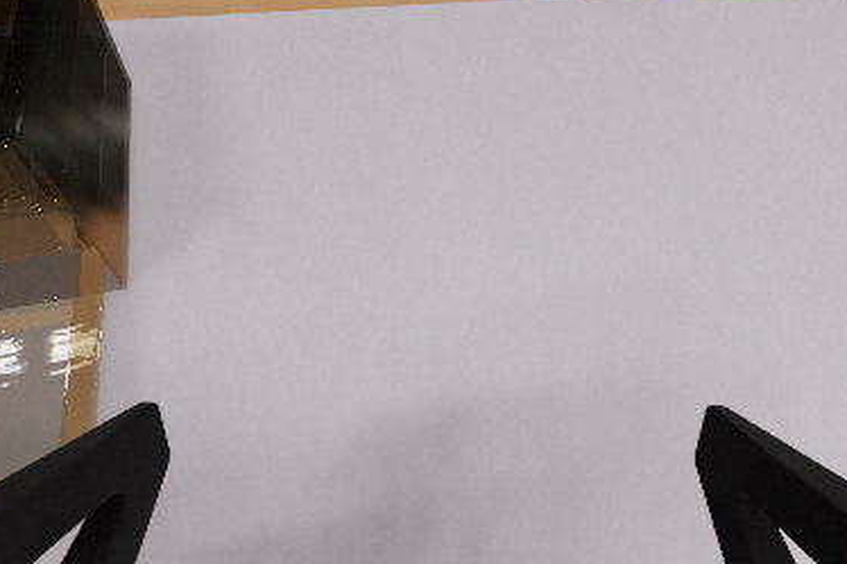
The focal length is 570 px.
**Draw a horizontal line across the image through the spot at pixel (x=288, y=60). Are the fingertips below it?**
Yes.

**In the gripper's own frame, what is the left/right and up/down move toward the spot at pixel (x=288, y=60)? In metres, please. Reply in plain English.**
The alignment correction needed for the spot at pixel (x=288, y=60) in the gripper's own frame is 0.094 m left and 0.020 m up.

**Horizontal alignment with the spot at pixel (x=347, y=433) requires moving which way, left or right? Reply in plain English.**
With respect to the fingers, the spot at pixel (x=347, y=433) is located on the left.

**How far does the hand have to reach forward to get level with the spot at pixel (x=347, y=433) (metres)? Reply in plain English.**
Along the tool axis, the spot at pixel (x=347, y=433) sits beyond the tool tip by 0.097 m.

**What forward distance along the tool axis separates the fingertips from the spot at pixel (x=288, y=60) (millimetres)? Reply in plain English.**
Along the tool axis, the spot at pixel (x=288, y=60) sits beyond the tool tip by 276 mm.

